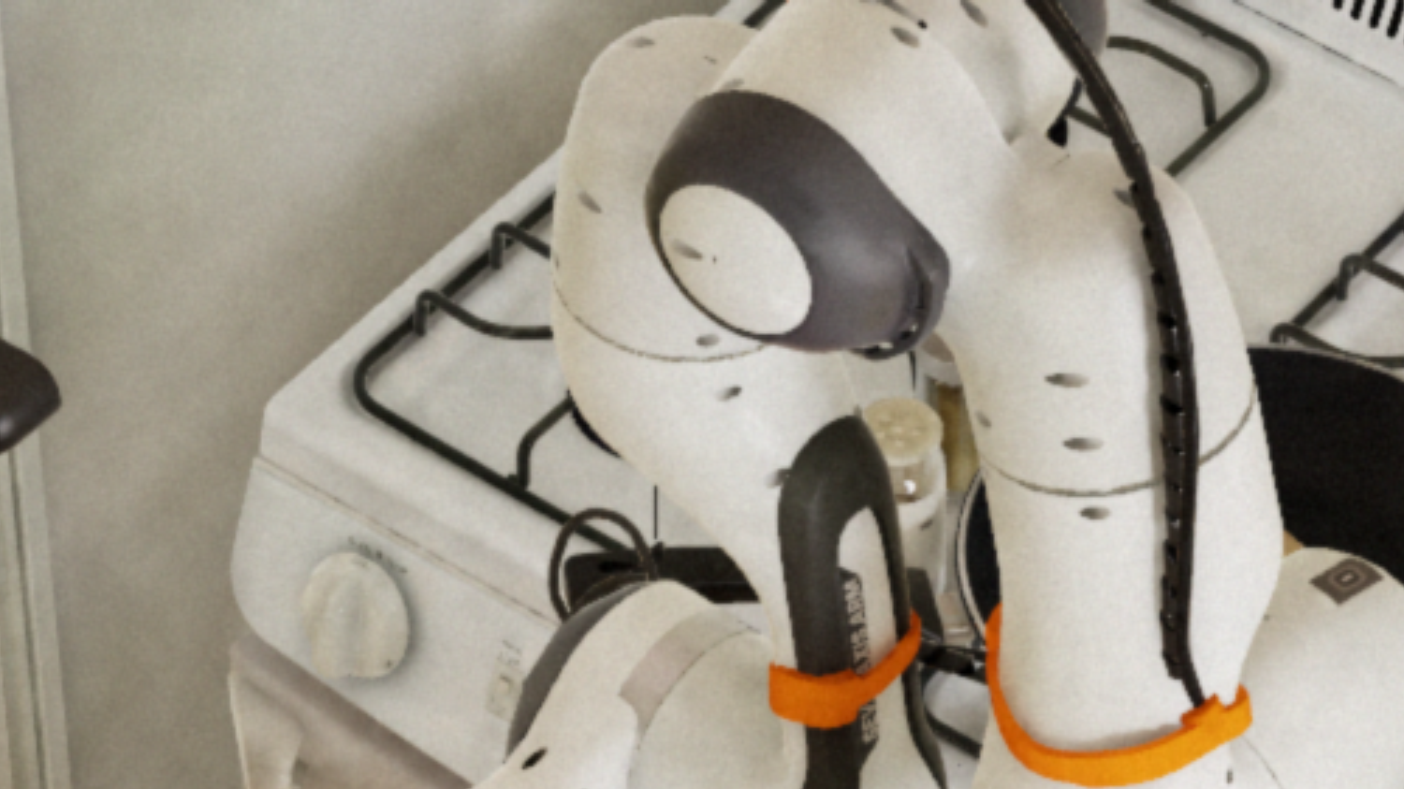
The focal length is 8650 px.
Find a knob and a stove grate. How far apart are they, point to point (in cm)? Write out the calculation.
Knob: at (343, 635), depth ≈ 406.9 cm
Stove grate: at (431, 299), depth ≈ 410.5 cm
Offset in the image plane ≈ 16.6 cm
Depth offset = 410.5 − 406.9 = 3.6 cm
Total distance = √(offset in the image plane² + depth offset²) = √(16.6² + 3.6²) = 17.0 cm
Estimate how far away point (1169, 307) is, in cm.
325.1
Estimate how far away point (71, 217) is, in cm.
404.7
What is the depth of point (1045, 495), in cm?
331.2
